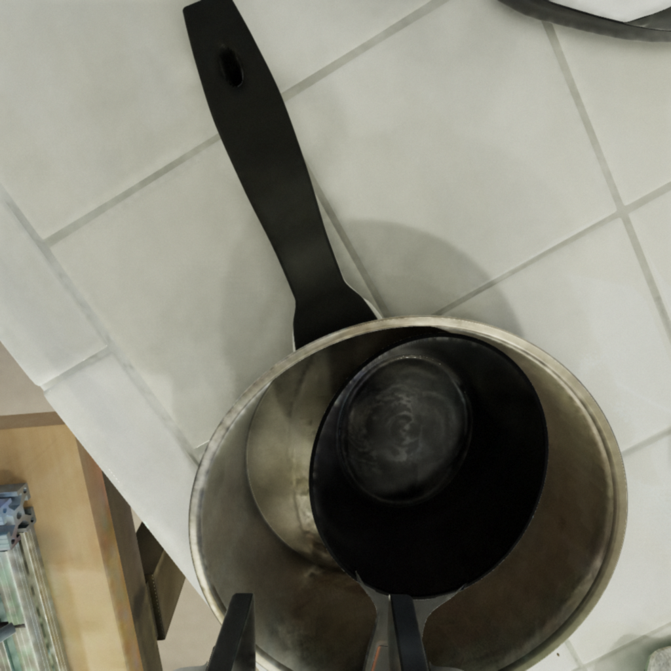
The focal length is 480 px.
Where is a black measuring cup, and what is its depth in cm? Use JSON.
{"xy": [415, 491], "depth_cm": 22.4}
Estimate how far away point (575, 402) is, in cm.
17.6
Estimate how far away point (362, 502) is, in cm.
21.7
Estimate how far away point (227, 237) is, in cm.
20.5
